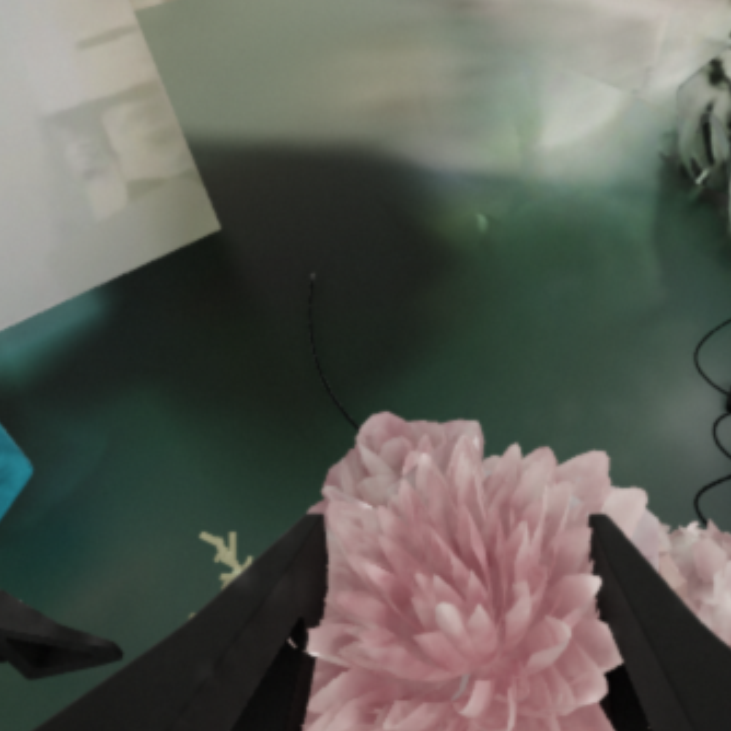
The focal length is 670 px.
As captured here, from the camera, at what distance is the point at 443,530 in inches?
4.88

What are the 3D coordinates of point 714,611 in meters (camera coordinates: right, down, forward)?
(0.080, 0.056, 0.150)

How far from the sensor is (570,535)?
10.8 centimetres

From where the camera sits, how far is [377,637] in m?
0.104

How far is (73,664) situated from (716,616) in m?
0.409

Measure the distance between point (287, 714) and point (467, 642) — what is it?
2.6 cm

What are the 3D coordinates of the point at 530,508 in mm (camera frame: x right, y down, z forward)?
(28, 23, 108)

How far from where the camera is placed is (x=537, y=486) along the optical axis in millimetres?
118

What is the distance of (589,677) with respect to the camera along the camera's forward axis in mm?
98

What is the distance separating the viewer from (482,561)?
0.367 feet

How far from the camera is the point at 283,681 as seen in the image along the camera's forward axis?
0.109 metres

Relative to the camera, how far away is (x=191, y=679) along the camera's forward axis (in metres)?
0.079

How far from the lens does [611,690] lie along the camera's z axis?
0.325ft

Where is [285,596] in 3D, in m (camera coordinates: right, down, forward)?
(-0.008, 0.030, 0.101)
